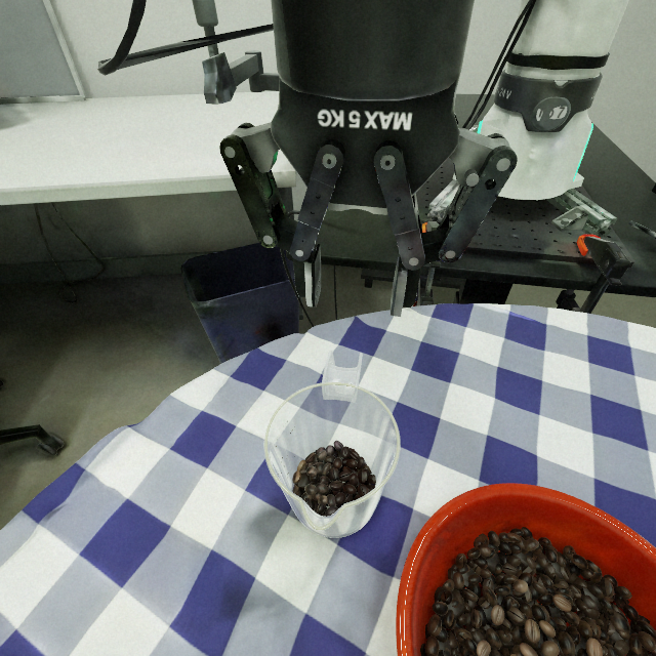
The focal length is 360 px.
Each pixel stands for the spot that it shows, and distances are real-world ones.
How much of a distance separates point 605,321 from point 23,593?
1.881 ft

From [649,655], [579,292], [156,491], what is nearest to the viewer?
[649,655]

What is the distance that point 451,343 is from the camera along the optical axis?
0.39 metres

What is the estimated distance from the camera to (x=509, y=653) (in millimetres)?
197

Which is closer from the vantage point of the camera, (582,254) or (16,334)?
(582,254)

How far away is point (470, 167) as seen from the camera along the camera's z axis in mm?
164

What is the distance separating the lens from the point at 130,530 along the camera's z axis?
0.26 m

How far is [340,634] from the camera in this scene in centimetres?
21.8

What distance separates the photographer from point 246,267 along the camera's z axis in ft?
3.98

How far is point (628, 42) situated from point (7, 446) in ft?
8.15

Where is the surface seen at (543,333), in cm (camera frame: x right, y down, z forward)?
(23.9, 0.6, 39.8)

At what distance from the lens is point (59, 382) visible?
1.29m

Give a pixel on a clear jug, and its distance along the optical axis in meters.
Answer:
(311, 415), 0.264 meters

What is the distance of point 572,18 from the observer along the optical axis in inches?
15.41

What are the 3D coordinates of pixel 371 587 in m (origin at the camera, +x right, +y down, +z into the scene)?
(0.028, 0.170, 0.235)

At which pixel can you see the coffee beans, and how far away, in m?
(485, 601), 0.213 m

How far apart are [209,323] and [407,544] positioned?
0.89m

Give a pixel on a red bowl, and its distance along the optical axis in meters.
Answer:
(507, 513), 0.231 meters

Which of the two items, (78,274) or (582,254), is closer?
(582,254)

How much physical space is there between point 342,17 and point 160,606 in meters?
0.32
